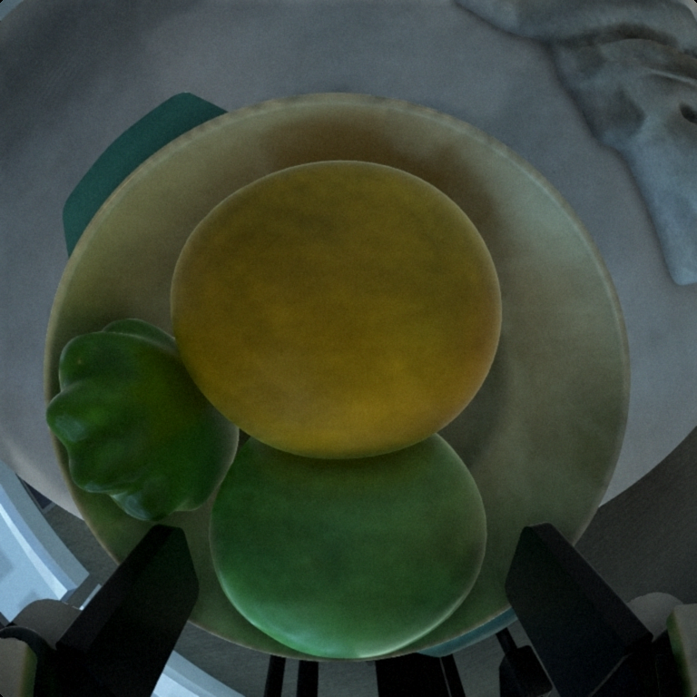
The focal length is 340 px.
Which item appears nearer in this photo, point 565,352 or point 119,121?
point 565,352

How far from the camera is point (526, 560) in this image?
54 millimetres

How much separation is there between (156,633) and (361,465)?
53mm

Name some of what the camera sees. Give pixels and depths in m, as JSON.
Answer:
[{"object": "yellow toy food", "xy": [348, 318], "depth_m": 0.041}]

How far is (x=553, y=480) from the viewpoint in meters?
0.072

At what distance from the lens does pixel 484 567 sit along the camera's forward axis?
74mm

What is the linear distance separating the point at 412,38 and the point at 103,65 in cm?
14.7

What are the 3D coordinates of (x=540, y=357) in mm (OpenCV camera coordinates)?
(53, 2, 84)

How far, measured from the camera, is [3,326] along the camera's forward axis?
0.351 feet

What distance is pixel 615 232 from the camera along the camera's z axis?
10.8 centimetres

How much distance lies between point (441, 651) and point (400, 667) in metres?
0.332

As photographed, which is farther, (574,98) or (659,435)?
(659,435)

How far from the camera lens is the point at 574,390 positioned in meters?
0.070

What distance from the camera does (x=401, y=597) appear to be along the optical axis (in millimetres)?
46

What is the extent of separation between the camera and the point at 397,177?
4.8 centimetres

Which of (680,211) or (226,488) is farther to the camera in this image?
(680,211)

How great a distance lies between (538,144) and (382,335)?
12.3 centimetres

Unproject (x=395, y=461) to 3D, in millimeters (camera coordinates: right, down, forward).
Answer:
(9, 22, 62)
